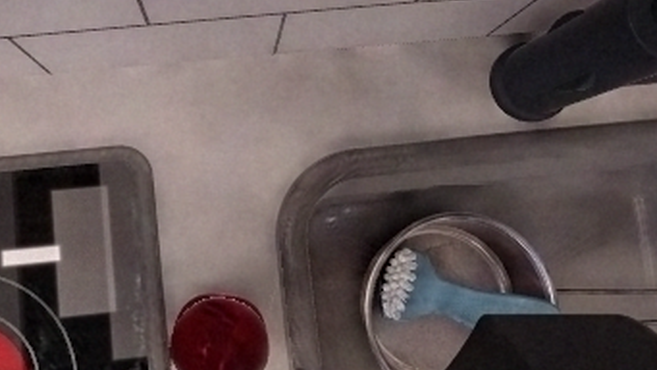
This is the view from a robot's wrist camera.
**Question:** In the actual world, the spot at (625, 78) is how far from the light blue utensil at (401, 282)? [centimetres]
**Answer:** 12.4 cm

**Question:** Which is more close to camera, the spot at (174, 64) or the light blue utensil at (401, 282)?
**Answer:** the spot at (174, 64)

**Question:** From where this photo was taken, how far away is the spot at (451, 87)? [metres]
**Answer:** 0.214 m

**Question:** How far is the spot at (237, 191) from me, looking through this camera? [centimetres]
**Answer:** 18.4 cm

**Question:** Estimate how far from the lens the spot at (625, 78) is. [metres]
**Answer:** 0.173 m

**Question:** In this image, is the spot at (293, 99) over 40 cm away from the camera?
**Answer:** no

